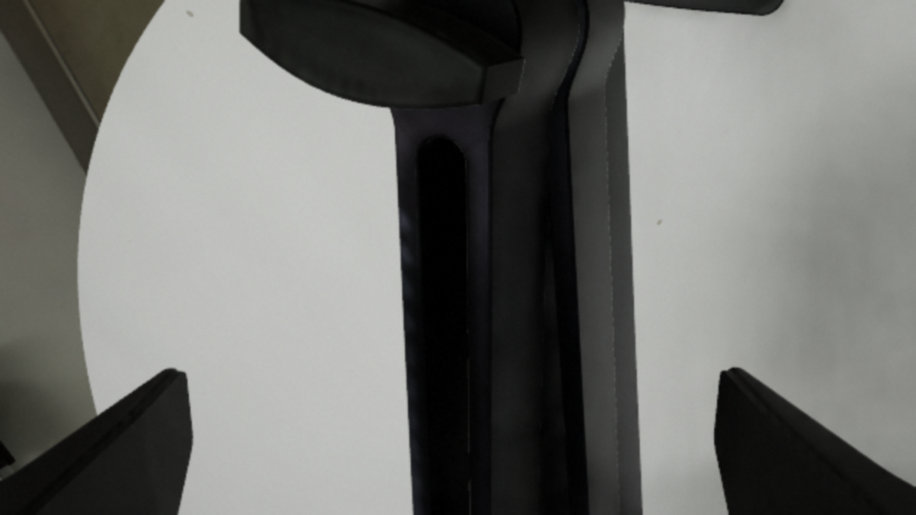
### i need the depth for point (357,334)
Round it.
Approximately 0.47 meters.

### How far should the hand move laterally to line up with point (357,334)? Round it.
Left by 0.07 meters.

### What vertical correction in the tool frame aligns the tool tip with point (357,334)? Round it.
Down by 0.12 meters.

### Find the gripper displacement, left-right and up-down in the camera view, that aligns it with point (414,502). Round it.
Left by 0.01 meters and down by 0.04 meters.

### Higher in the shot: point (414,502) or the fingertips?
The fingertips.

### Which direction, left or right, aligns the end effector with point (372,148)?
Left.

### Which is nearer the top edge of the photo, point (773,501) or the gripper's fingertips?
The gripper's fingertips.

